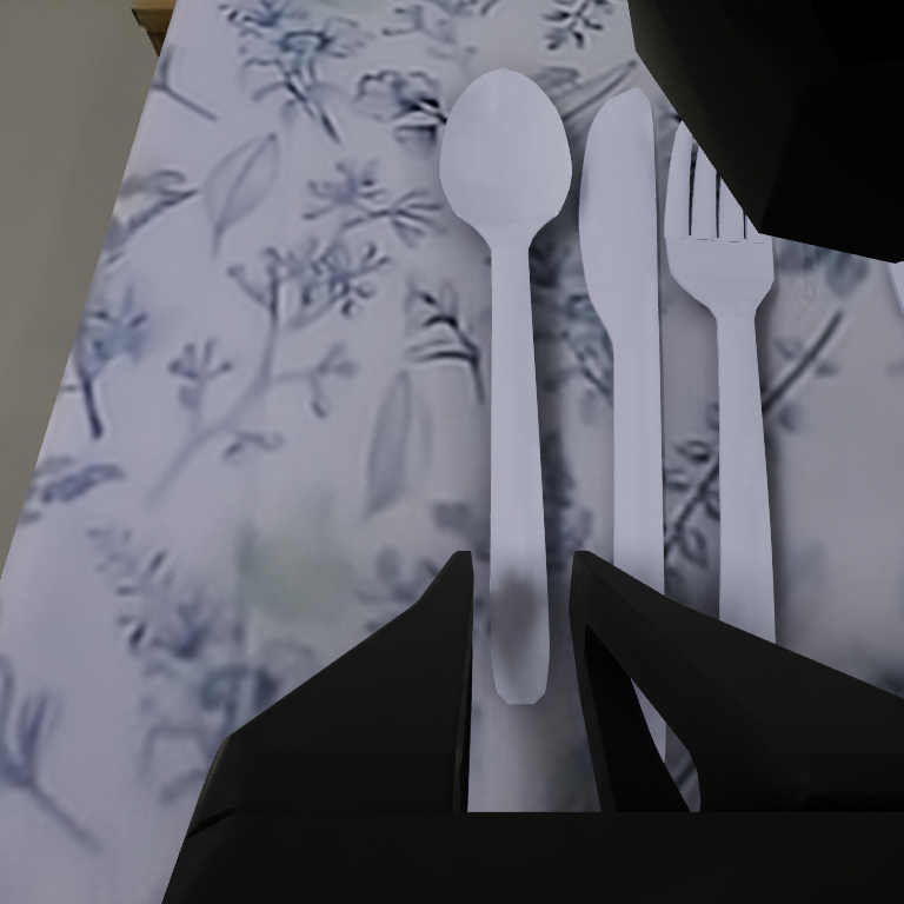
end-effector offset to the white plastic knife near 613,260: Right: 2.6 centimetres, up: 4.8 centimetres and forward: 6.4 centimetres
Fingers up or down in cam image for the white plastic spoon near 506,118: Up
TCP lateral offset to the point at 609,133: Right: 2.8 centimetres
left or right from the gripper to the point at 615,420: Right
gripper advance to level with the white plastic spoon near 506,118: 9.2 centimetres
